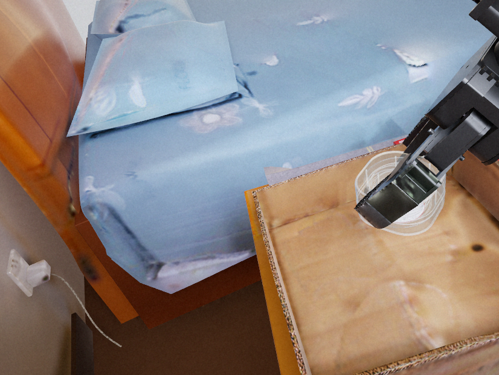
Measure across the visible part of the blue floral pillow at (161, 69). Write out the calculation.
Real size ≈ 45.8 cm
Edge pixels: (84, 87), (231, 54)
Size in the image = √((231 - 84)² + (87 - 54)²) = 151 px
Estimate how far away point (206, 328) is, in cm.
113.2
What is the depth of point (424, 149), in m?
0.303
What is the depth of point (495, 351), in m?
0.305
